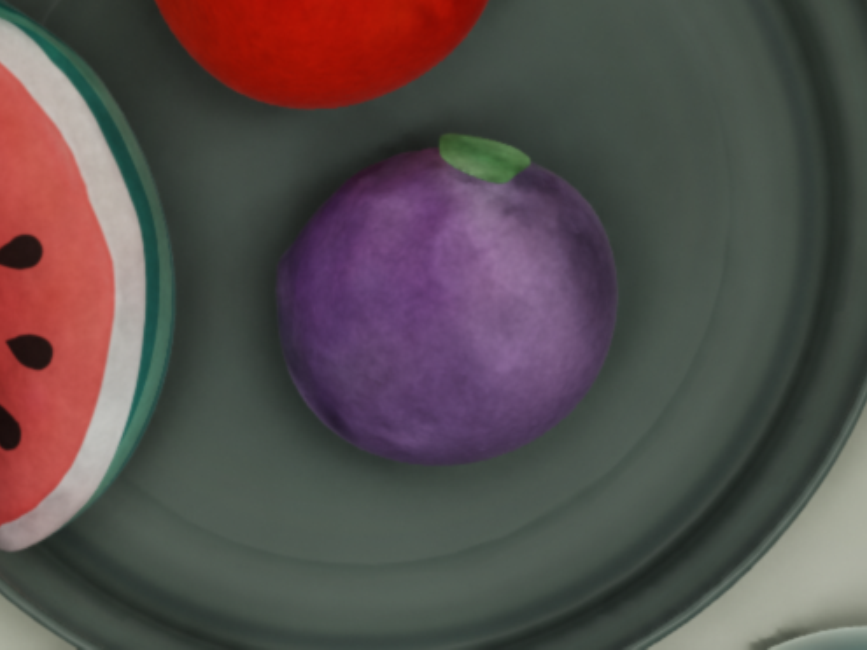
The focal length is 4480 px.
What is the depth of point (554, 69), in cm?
105.5
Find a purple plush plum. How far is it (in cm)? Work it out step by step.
Pixel: (466, 233)
Endpoints: (289, 371), (607, 239)
Size in the image = √((607 - 289)² + (371 - 239)²) = 344 px
Actual size ≈ 7.8 cm
Distance = focal length · actual size / size in the image = 4480 · 7.8 / 344 = 101.6 cm
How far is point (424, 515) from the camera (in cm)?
103.6
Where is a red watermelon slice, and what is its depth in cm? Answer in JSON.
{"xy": [6, 102], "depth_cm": 99.6}
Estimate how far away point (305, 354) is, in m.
1.003
